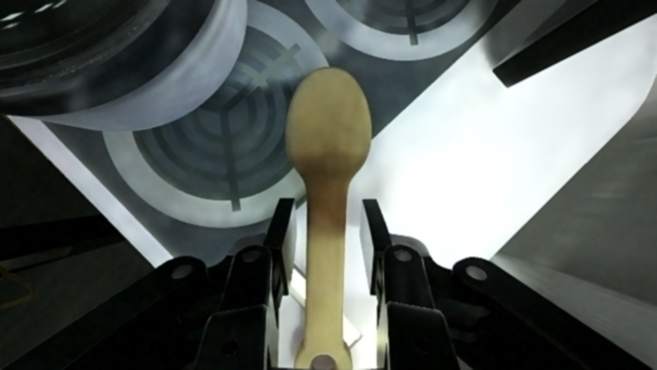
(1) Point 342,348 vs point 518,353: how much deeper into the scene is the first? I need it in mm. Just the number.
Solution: 54
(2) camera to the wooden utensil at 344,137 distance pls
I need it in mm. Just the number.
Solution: 117
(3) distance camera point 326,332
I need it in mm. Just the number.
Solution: 116
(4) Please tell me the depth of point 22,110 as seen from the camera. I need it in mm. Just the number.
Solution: 71
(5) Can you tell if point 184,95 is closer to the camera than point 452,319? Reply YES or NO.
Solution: NO
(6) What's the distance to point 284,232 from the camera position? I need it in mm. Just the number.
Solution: 88
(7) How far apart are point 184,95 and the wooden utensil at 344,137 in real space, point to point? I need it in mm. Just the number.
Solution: 70
